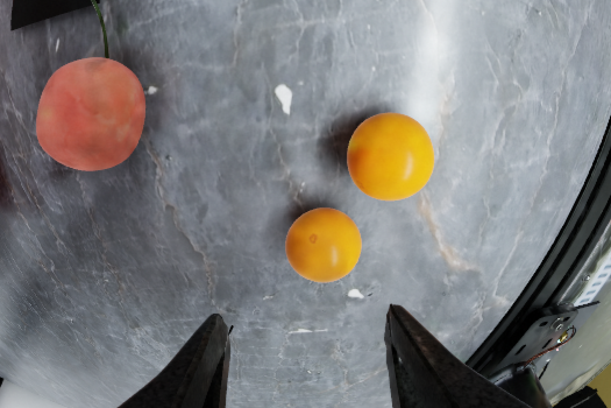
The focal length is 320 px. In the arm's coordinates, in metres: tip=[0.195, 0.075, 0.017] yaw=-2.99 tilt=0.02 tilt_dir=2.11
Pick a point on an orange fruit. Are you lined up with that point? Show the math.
Orange fruit: at (382, 170)
Spot straight below the gripper: (303, 269)
Gap right in the image ≈ 0.027 m
Gap up in the image ≈ 0.042 m
Image right, in the arm's axes = (cos(yaw), sin(yaw)) = (cos(-2.99), sin(-2.99)) = (-0.989, -0.151)
Image up, in the arm's axes = (-sin(yaw), cos(yaw)) = (0.151, -0.989)
Move = gap right × image right + gap up × image up = 0.027 × (-0.989, -0.151) + 0.042 × (0.151, -0.989) = (-0.020, -0.046) m
Target = tip + move = (0.195, 0.075) + (-0.020, -0.046) = (0.175, 0.029) m
Distance to move = √((-0.020)² + (-0.046)²) = 0.050 m
Lined up (within 0.02 m)? 0.050 ≥ 0.02, so no
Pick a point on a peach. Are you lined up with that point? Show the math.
Peach: at (105, 107)
Spot straight below the gripper: (303, 269)
Gap right in the image ≈ -0.060 m
Gap up in the image ≈ 0.070 m
Image right, in the arm's axes = (cos(yaw), sin(yaw)) = (cos(-2.99), sin(-2.99)) = (-0.989, -0.151)
Image up, in the arm's axes = (-sin(yaw), cos(yaw)) = (0.151, -0.989)
Move = gap right × image right + gap up × image up = -0.060 × (-0.989, -0.151) + 0.070 × (0.151, -0.989) = (0.070, -0.060) m
Target = tip + move = (0.195, 0.075) + (0.070, -0.060) = (0.265, 0.015) m
Distance to move = √(0.070² + (-0.060)²) = 0.092 m
Lined up (within 0.02 m)? 0.092 ≥ 0.02, so no
